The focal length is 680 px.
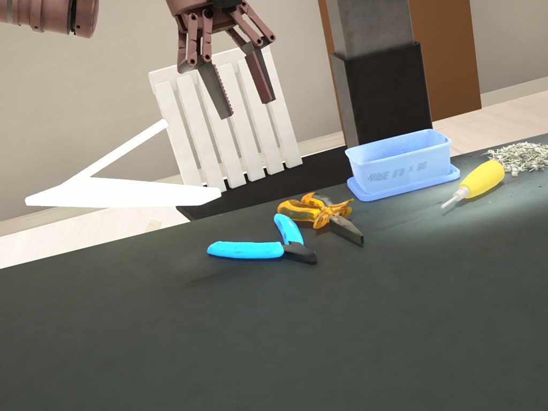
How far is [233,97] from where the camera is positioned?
2.118 metres

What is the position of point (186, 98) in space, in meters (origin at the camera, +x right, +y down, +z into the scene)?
(-0.264, -0.324, 2.063)

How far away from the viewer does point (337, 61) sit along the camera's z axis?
48.91 inches

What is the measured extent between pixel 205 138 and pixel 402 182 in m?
1.395

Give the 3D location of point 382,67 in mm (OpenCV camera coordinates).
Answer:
(190, -241, 1190)

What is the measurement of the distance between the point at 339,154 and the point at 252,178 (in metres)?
0.297

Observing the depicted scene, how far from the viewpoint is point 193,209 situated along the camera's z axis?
202.5cm

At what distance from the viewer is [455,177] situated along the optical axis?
752 mm

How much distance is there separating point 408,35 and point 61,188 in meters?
1.226

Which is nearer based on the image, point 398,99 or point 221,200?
point 398,99

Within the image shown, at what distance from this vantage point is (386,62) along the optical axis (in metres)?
1.188

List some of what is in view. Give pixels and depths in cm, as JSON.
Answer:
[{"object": "orange pliers", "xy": [319, 204], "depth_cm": 73.9}, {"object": "blue tub lid", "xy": [360, 195], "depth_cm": 75.3}, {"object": "light blue cutters", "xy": [305, 253], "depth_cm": 63.5}]

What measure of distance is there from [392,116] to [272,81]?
99.7 cm

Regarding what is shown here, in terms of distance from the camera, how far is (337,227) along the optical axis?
677 millimetres

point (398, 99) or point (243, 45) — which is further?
point (398, 99)

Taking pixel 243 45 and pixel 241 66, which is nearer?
pixel 243 45

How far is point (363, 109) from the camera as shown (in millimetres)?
1210

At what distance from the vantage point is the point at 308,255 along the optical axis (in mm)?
631
